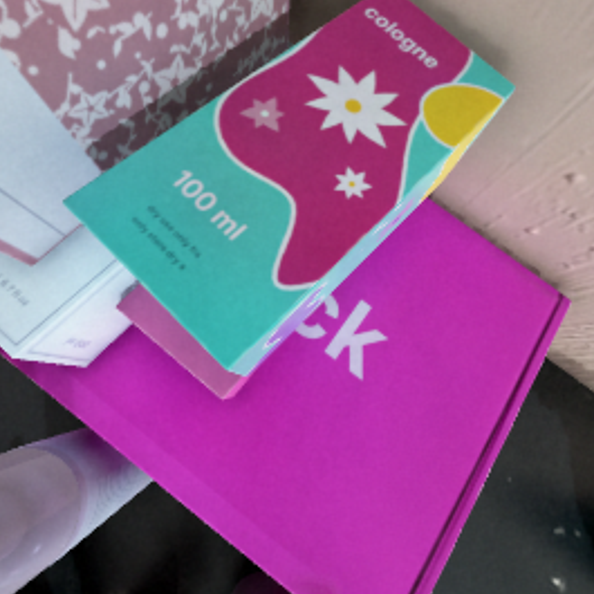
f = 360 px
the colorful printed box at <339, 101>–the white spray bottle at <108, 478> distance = 20.2 cm
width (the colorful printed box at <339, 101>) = 7.2 cm
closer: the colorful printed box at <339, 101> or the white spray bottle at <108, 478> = the colorful printed box
